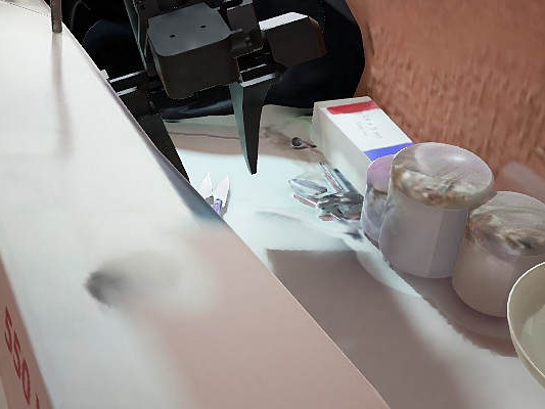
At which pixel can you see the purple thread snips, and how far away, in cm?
[207,190], 68.4 cm

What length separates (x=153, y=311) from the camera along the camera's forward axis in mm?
265

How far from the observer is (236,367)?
0.816ft

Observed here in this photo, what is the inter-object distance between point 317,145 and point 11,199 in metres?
0.471

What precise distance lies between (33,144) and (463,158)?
0.359 meters

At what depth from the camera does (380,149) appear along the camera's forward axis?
2.271 ft

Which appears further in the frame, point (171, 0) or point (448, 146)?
point (448, 146)

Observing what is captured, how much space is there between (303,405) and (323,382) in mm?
11

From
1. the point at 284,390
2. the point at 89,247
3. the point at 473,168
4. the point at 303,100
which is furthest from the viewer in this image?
the point at 303,100

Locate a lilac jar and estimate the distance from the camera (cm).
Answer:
(380,166), 64.2 cm

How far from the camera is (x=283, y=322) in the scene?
26.5 cm

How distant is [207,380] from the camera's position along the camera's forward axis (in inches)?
9.60

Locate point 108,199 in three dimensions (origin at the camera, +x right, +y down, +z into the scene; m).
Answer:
(-0.059, -0.002, 0.310)

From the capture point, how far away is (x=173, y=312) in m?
0.265

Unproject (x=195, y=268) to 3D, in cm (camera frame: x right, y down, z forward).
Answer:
(-2.5, 2.1, 28.3)

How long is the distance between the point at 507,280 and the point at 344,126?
0.682ft

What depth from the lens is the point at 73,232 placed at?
294 mm

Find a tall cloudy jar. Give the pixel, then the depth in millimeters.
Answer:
(447, 191), 581 millimeters

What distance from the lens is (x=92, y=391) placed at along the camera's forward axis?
0.238m

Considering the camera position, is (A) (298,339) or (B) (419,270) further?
(B) (419,270)
